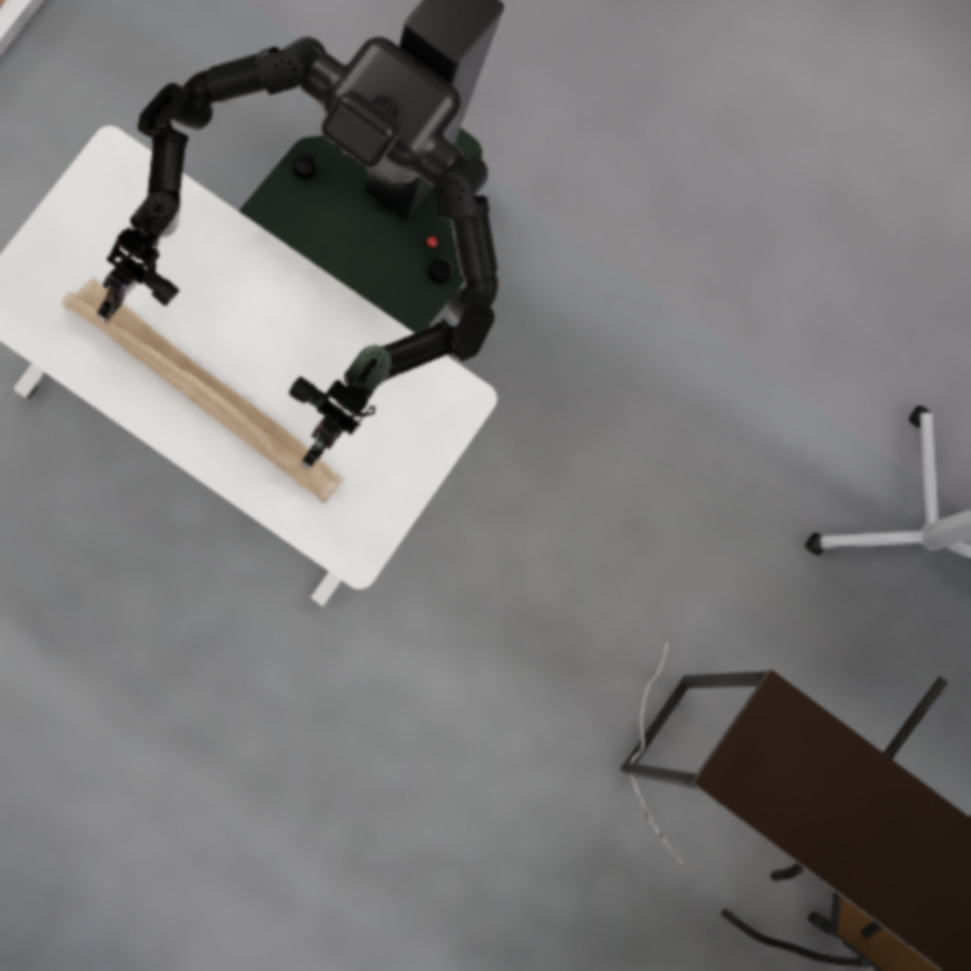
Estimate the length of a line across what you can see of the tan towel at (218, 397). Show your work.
True size ≈ 78.9 cm
Endpoints: (78, 291), (337, 487)
Apparent size = √((337 − 78)² + (487 − 291)²) = 325 px
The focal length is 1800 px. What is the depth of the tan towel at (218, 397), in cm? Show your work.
Distance = focal length × true size / apparent size = 1800 × 78.9 / 325 = 437.0 cm
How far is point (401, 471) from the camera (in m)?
4.345
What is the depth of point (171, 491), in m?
5.084
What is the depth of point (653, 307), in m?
5.323
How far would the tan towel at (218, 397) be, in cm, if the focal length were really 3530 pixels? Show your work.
Distance = focal length × true size / apparent size = 3530 × 78.9 / 325 = 857.0 cm
